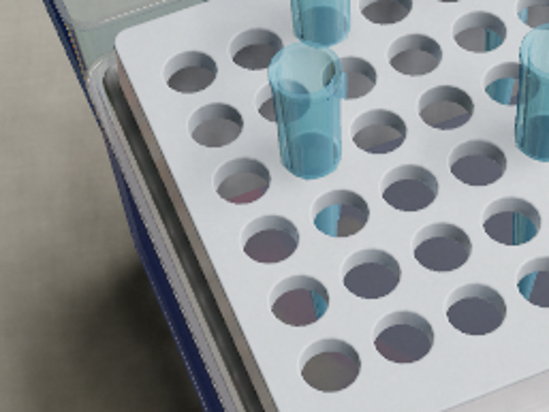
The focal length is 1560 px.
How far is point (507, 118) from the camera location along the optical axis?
0.22m

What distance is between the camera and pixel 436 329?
0.20 metres

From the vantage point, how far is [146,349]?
27.4cm

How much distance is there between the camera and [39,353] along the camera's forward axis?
274 millimetres

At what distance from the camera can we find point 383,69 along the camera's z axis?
0.23m

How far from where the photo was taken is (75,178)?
295 mm

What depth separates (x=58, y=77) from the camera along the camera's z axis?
1.011 feet

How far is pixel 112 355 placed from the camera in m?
0.27

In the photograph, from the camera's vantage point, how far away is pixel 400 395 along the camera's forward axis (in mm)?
200
